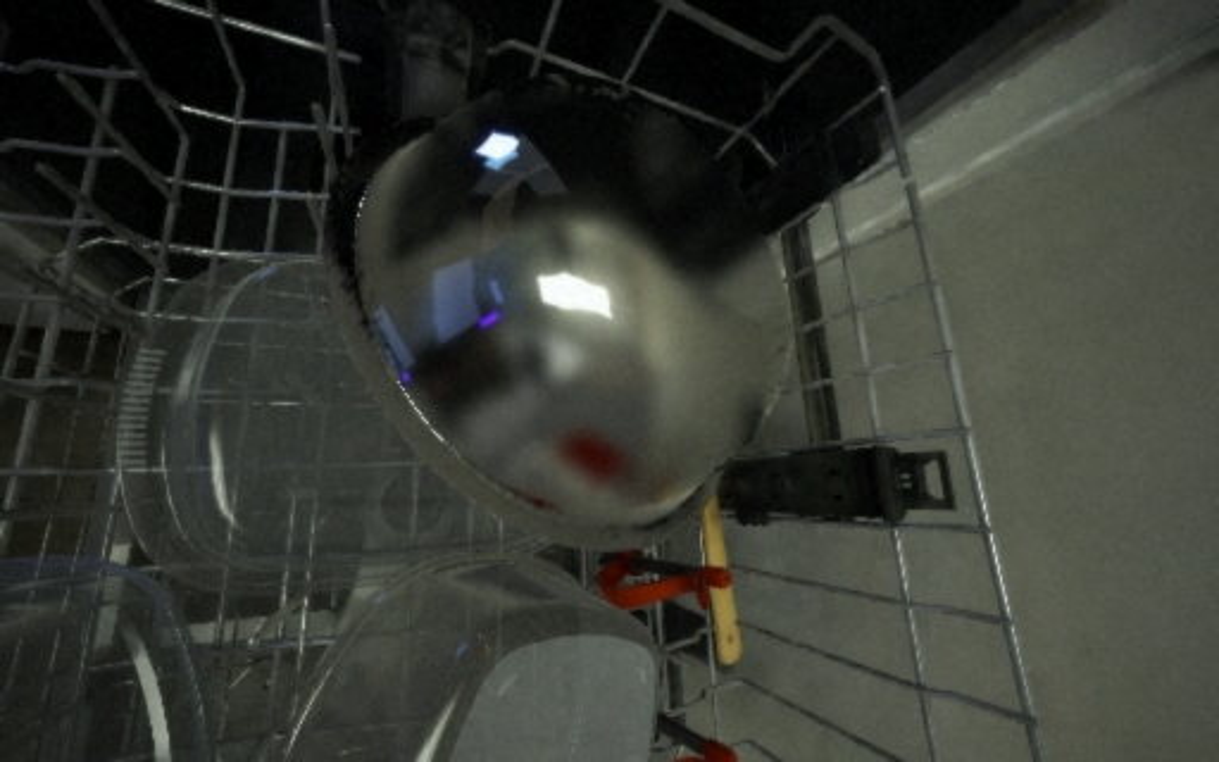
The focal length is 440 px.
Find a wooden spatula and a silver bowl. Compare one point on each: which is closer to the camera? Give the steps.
Wooden spatula: at (724, 610), depth ~ 34.4 cm
Silver bowl: at (617, 410), depth ~ 16.9 cm
Compare the depths: 16.9 < 34.4
Closer to the camera: silver bowl
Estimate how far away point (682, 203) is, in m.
0.201
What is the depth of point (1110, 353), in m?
0.270
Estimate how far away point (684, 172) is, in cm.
21.9
